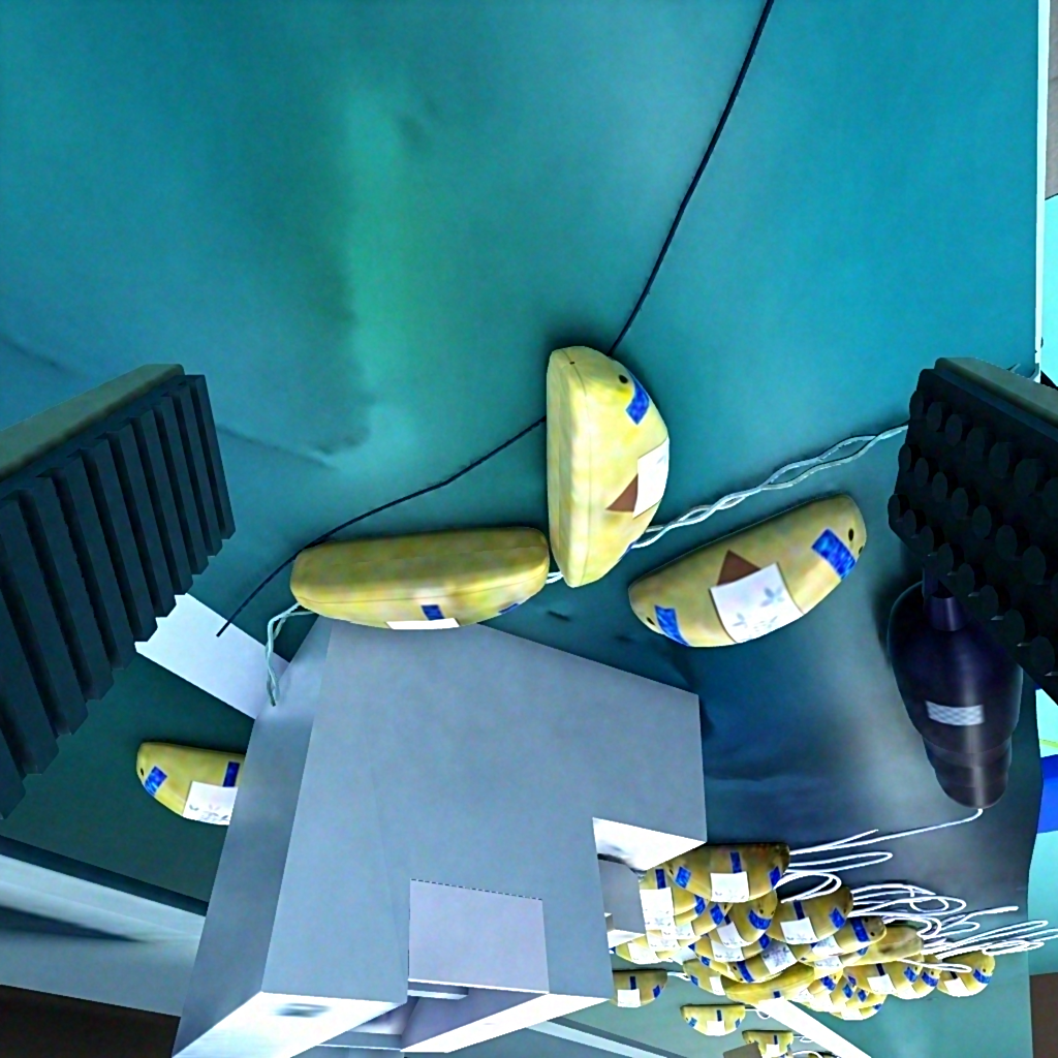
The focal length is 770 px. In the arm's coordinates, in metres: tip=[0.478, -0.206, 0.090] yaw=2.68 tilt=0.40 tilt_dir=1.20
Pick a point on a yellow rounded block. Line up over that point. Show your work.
Yellow rounded block: at (382, 568)
Where the gripper would land: (526, 92)
Gap right in the picture ≈ -0.053 m
Gap up in the picture ≈ -0.147 m
Picture right, in the arm's axes = (cos(yaw), sin(yaw)) = (cos(2.68), sin(2.68)) = (-0.895, 0.445)
Picture up, in the arm's axes = (-sin(yaw), cos(yaw)) = (-0.445, -0.895)
Move = gap right * picture right + gap up * picture up = -0.053 * (-0.895, 0.445) + (-0.147) * (-0.445, -0.895) = (0.113, 0.108) m
Goal = tip + move = (0.478, -0.206) + (0.113, 0.108) = (0.591, -0.098) m
Distance to move = sqrt(0.113^2 + 0.108^2) = 0.156 m
Lined up before moving (within 0.02 m)? 0.156 >= 0.02, so no
